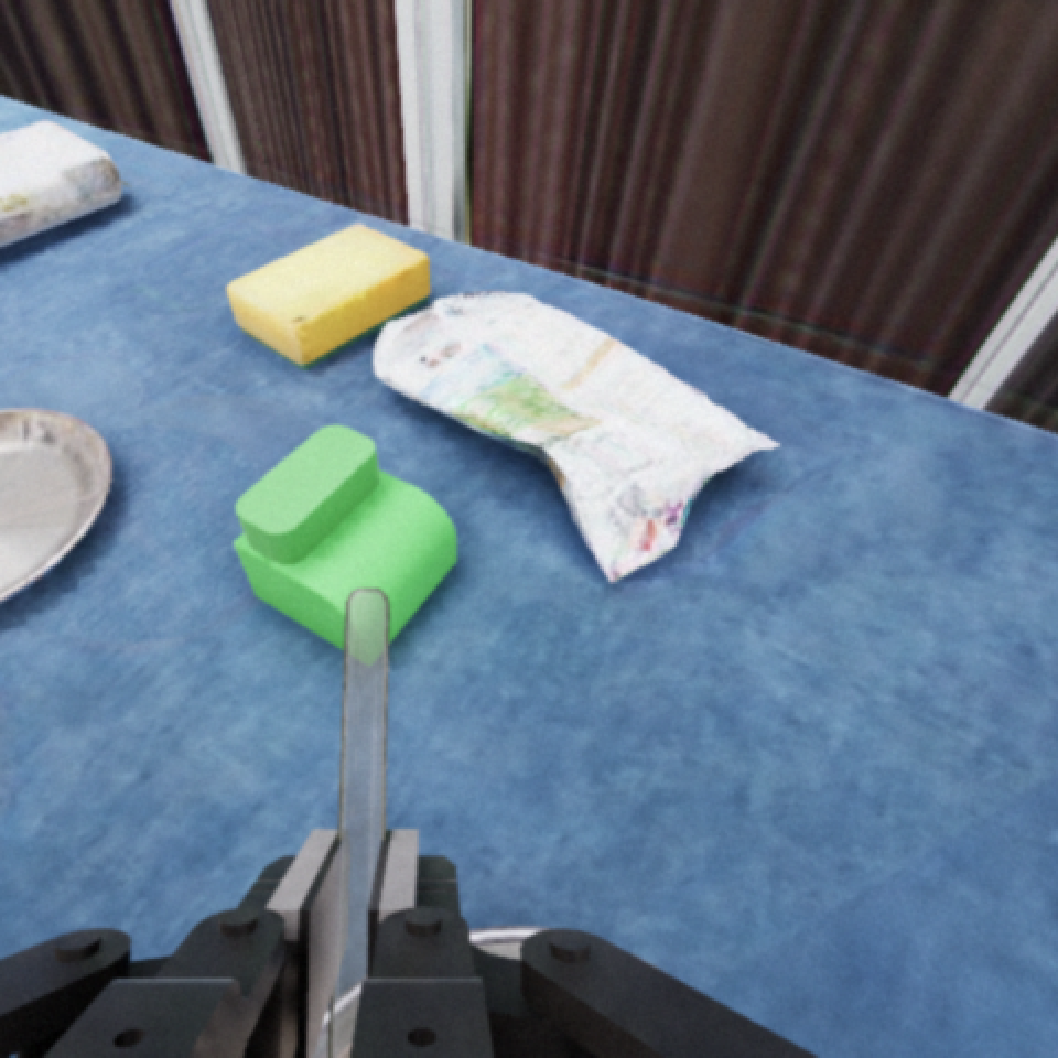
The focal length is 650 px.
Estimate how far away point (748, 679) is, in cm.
24.5
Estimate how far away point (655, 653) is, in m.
0.253
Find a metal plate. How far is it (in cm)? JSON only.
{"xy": [12, 521], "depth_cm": 30.8}
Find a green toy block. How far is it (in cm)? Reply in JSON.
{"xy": [322, 510], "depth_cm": 24.0}
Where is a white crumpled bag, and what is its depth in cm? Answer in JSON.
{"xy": [611, 433], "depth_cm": 29.1}
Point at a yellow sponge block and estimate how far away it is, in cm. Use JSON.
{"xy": [309, 285], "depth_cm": 38.1}
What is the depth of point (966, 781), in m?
0.218
